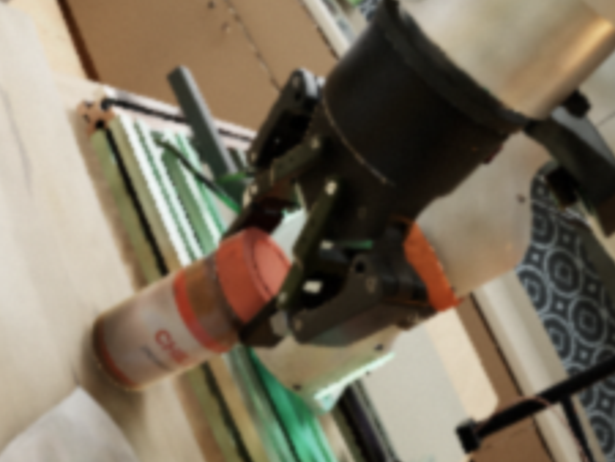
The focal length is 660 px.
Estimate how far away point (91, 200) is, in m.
0.455
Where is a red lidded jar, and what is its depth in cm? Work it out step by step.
Location: (173, 343)
Edge pixels: (147, 287), (187, 368)
Size in the image = √((187 - 147)² + (368 - 287)²) = 90 px
Physical size ≈ 5.0 cm
Depth = focal length · physical size / size in the image = 660 · 5.0 / 90 = 36.7 cm
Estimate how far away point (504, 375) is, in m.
1.703
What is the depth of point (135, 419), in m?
0.374
